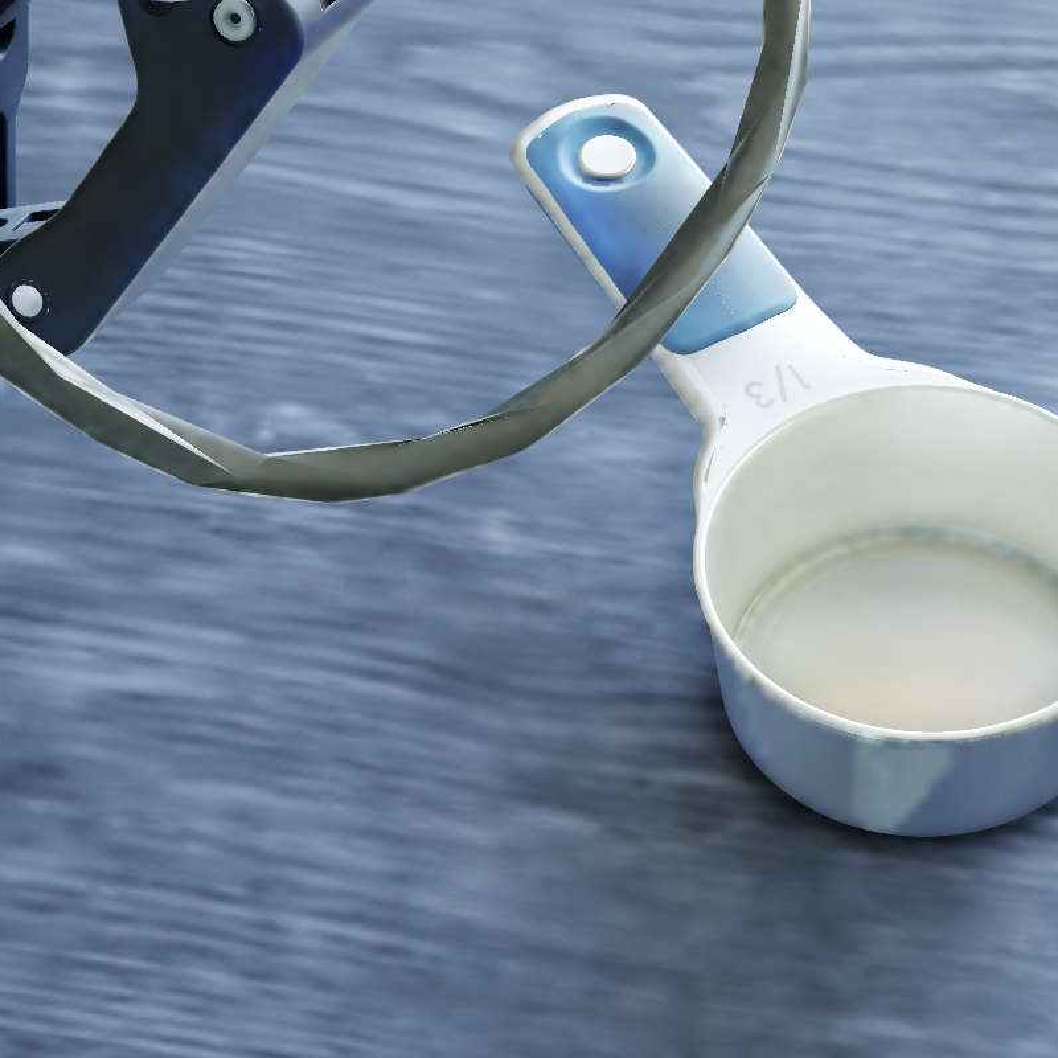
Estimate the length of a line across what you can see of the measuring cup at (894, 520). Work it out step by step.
True size ≈ 6.5 cm
Opposite edges: (749, 757), (978, 385)
Size in the image = √((978 - 749)² + (757 - 385)²) = 437 px
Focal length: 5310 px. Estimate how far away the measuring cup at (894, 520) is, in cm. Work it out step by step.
Distance from the camera = focal length × true size / size in the image = 5310 × 6.5 / 437 = 79.0 cm
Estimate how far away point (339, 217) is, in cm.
83.4
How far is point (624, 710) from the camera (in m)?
0.77
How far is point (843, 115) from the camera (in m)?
0.85
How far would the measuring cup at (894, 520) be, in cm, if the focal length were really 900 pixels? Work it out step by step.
Distance from the camera = focal length × true size / size in the image = 900 × 6.5 / 437 = 13.4 cm
